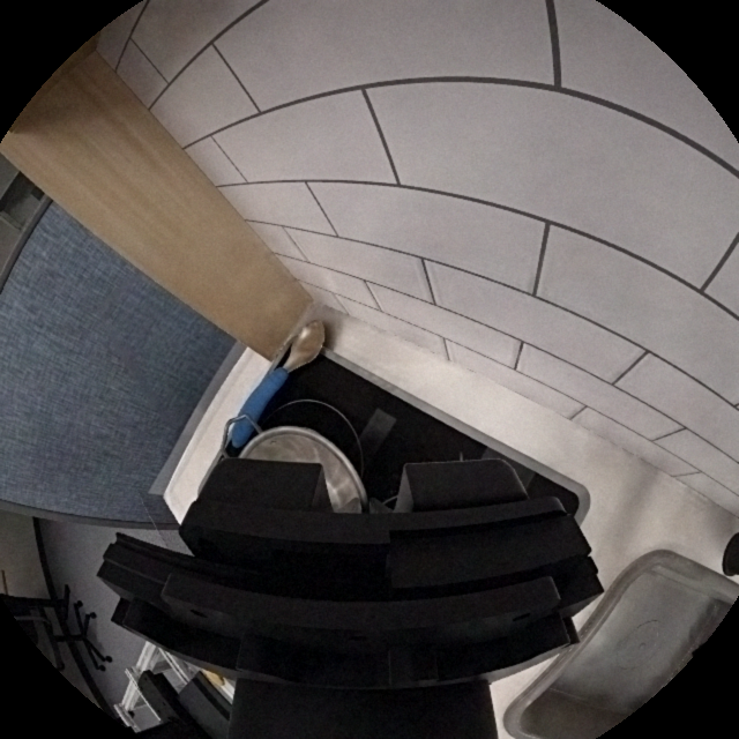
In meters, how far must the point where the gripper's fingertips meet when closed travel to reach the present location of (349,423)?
0.08

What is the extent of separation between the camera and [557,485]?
154 millimetres

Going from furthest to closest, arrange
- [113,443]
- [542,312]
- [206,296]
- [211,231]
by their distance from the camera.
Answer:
[113,443]
[206,296]
[211,231]
[542,312]

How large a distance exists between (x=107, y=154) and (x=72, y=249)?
14.1 cm

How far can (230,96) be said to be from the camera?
0.07 meters

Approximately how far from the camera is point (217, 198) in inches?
6.30

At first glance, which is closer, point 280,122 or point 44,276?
point 280,122

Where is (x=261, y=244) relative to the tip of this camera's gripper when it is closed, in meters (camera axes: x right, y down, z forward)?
(-0.081, -0.169, 0.058)

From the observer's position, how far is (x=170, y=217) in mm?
142

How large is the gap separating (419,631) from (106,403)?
1.219 feet

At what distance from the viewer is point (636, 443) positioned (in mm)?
129

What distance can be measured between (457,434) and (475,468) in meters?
0.15

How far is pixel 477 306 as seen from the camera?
129mm

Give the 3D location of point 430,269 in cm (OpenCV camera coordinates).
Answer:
(2.7, -4.4, 12.5)

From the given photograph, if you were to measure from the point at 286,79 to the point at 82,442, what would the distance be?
1.274 feet

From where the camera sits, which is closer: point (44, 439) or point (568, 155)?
point (568, 155)

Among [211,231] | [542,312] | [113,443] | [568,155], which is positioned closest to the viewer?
[568,155]

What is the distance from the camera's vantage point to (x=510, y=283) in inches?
3.92

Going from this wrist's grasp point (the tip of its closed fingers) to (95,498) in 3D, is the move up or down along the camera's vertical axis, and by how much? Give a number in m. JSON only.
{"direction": "down", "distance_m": 0.098}

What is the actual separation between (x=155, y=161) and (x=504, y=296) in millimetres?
204

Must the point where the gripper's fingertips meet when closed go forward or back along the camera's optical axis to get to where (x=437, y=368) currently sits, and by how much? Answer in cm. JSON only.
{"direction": "forward", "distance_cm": 6.7}

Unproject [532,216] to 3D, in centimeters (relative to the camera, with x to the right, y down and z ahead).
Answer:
(4.5, -4.2, 6.7)

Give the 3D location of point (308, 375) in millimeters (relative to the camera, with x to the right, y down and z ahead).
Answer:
(-51, 5, 247)

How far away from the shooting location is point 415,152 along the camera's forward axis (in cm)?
7.0

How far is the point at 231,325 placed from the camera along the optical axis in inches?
8.68

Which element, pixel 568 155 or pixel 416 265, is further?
pixel 416 265
